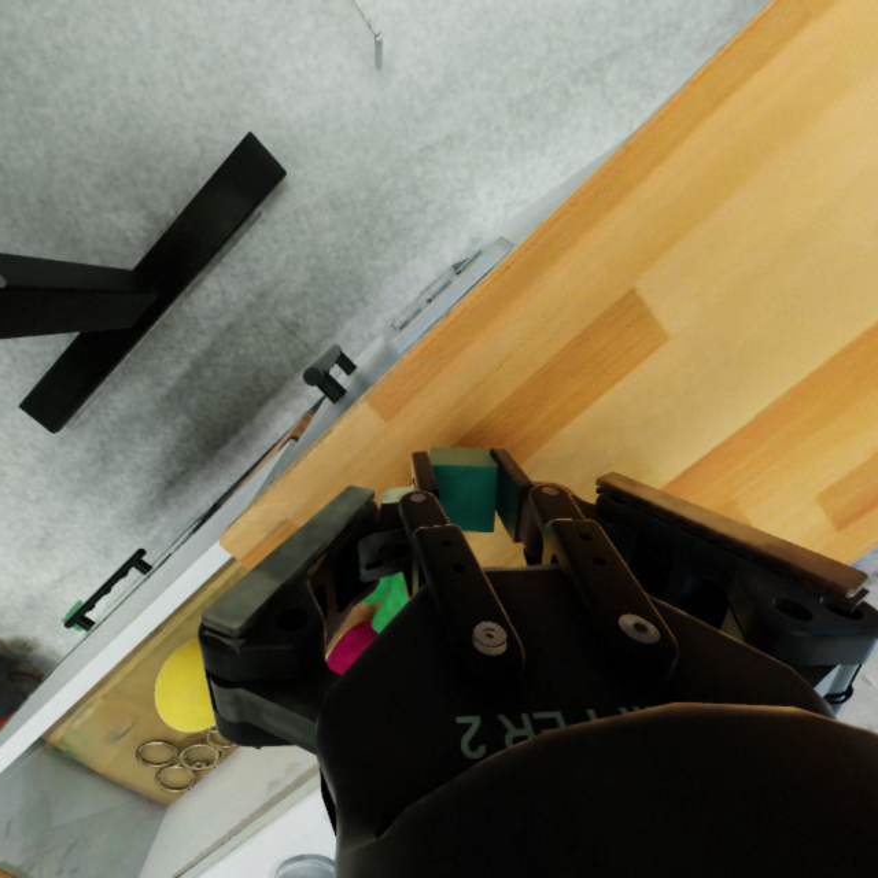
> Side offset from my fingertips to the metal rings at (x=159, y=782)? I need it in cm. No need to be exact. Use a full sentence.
Compared with the fingertips, the metal rings at (x=159, y=782) sits off to the side by 24 cm to the left.
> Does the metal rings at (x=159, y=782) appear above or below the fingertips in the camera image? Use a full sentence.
The metal rings at (x=159, y=782) appears below the fingertips in the camera image.
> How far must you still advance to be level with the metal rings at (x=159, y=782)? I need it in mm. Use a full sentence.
Depth-wise, along the approach, the metal rings at (x=159, y=782) lies in front of the fingers by 96 mm.
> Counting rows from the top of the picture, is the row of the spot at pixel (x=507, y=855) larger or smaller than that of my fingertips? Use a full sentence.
The row number is larger for the spot at pixel (x=507, y=855).
